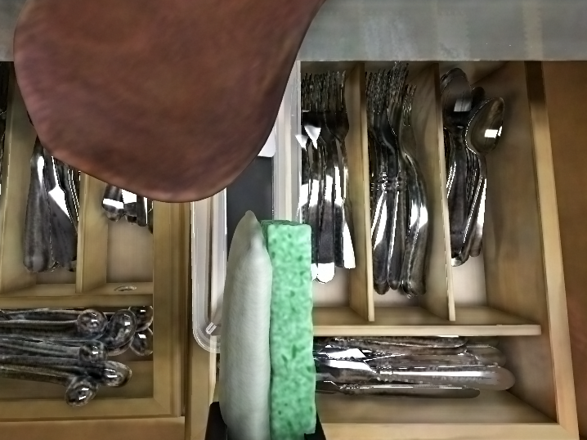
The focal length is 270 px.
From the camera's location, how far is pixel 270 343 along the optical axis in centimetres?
8.6

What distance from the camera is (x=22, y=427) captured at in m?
0.22

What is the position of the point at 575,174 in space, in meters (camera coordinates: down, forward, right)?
(-0.045, 0.291, 0.240)

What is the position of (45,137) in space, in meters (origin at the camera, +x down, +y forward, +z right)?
(-0.019, 0.051, -0.059)

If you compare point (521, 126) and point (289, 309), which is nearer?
point (289, 309)

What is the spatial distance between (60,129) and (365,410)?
277 millimetres

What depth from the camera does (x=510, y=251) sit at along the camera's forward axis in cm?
28.4

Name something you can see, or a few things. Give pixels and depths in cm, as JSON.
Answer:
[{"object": "fork", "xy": [392, 113], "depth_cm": 25.6}, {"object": "table knife", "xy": [409, 374], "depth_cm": 26.4}, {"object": "shiny metal cutlery", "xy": [96, 355], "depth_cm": 18.1}, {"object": "brown wooden cooking spoon", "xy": [181, 26], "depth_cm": 6.3}]

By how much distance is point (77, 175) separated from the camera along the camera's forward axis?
20.7 centimetres

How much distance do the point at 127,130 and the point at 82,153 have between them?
0.01 metres

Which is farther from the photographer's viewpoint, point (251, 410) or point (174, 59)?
point (251, 410)

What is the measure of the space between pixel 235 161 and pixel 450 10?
0.288 ft

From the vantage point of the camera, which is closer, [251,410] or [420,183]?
[251,410]

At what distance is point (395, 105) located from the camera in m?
0.26

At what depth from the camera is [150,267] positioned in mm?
239

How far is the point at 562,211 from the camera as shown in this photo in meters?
0.30

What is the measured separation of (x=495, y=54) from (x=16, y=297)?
0.33 meters

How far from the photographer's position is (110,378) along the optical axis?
18.2cm
